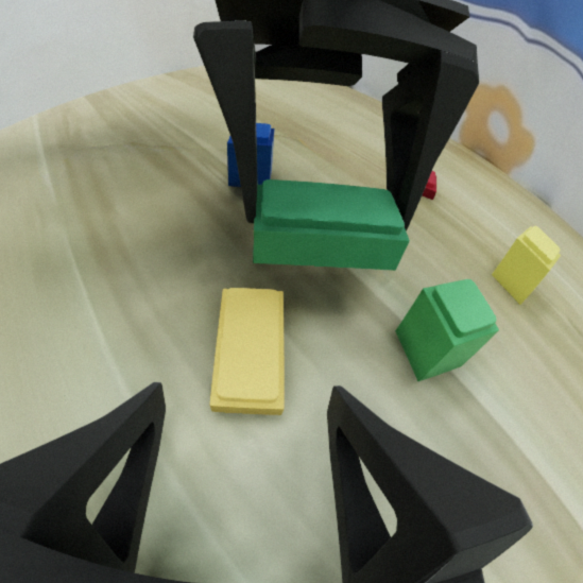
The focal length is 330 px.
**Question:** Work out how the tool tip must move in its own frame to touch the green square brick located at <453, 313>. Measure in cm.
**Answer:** Shift 8.9 cm to the right, 2.0 cm up and 2.5 cm forward.

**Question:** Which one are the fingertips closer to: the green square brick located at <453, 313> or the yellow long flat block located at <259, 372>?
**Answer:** That's the yellow long flat block.

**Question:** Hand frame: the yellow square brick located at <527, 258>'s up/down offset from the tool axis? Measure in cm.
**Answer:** 3.1 cm up.

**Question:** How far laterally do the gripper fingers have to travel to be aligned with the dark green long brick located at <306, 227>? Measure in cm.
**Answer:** Probably 2.2 cm to the right.

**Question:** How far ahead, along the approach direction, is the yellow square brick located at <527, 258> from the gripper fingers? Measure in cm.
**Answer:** Around 7.7 cm forward.

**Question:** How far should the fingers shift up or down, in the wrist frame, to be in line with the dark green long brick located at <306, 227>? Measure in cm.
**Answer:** That's 5.2 cm up, gripper frame.

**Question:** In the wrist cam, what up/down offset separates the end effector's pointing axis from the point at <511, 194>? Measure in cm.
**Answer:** The point at <511, 194> is 6.0 cm up.

